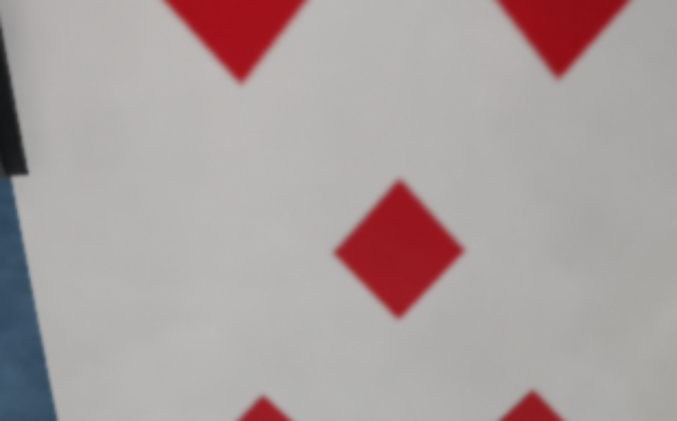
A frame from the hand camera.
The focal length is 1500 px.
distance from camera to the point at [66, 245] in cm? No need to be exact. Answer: 11
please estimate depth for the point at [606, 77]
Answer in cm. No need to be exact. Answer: 11
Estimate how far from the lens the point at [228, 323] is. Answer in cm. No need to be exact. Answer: 12
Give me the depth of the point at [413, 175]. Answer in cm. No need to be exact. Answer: 11
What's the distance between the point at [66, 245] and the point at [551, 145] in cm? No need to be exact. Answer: 4
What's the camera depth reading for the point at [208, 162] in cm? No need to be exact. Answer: 11
